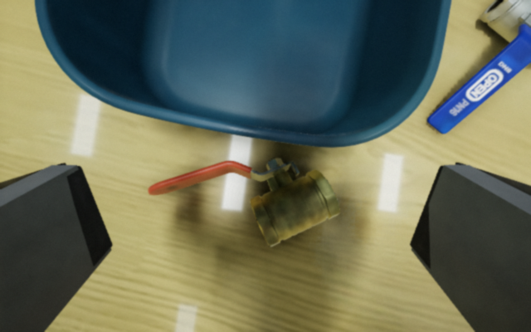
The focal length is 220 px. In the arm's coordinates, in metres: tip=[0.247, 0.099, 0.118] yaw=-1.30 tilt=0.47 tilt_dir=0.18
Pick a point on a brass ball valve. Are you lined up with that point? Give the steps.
Brass ball valve: at (308, 197)
Where the gripper would land: (258, 177)
Offset right in the picture: about 0.028 m
Offset up in the picture: about -0.011 m
Picture right, in the arm's axes = (cos(yaw), sin(yaw)) = (cos(-1.30), sin(-1.30)) = (0.267, -0.964)
Picture up, in the arm's axes = (-sin(yaw), cos(yaw)) = (0.964, 0.267)
Move = offset right * picture right + offset up * picture up = 0.028 * (0.267, -0.964) + (-0.011) * (0.964, 0.267) = (-0.003, -0.030) m
Target = tip + move = (0.247, 0.099) + (-0.003, -0.030) = (0.244, 0.069) m
Length of the move = sqrt((-0.003)^2 + (-0.030)^2) = 0.030 m
Lined up (within 0.02 m)? 0.030 >= 0.02, so no
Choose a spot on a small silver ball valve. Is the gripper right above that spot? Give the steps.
Small silver ball valve: at (502, 13)
Where the gripper would land: (258, 177)
Offset right in the picture: about 0.164 m
Offset up in the picture: about 0.109 m
Picture right, in the arm's axes = (cos(yaw), sin(yaw)) = (cos(-1.30), sin(-1.30)) = (0.267, -0.964)
Picture up, in the arm's axes = (-sin(yaw), cos(yaw)) = (0.964, 0.267)
Move = offset right * picture right + offset up * picture up = 0.164 * (0.267, -0.964) + 0.109 * (0.964, 0.267) = (0.149, -0.129) m
Target = tip + move = (0.247, 0.099) + (0.149, -0.129) = (0.396, -0.030) m
Length of the move = sqrt(0.149^2 + (-0.129)^2) = 0.197 m
Lined up (within 0.02 m)? 0.197 >= 0.02, so no
